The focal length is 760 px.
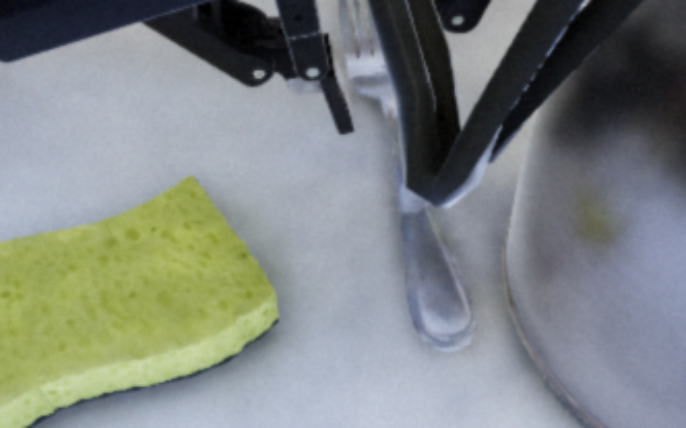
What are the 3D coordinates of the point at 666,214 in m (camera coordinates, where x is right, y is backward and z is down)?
(0.081, -0.188, 0.000)

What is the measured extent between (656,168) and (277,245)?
159 mm

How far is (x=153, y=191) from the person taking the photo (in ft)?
1.077

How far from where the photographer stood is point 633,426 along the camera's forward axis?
0.747ft

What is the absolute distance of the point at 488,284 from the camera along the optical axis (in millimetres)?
291

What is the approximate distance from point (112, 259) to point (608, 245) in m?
0.173

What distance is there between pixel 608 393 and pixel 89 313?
0.174 metres

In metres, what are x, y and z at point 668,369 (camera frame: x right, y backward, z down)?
(0.089, -0.202, 0.042)

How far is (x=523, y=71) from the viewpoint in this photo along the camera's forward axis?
9.8 centimetres

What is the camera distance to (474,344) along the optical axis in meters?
0.274

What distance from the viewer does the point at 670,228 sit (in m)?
0.187

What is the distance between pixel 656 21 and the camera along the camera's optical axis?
205 mm

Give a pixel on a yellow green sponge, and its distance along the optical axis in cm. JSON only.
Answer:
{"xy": [36, 335], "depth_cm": 25.7}

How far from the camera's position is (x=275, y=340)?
0.911 ft
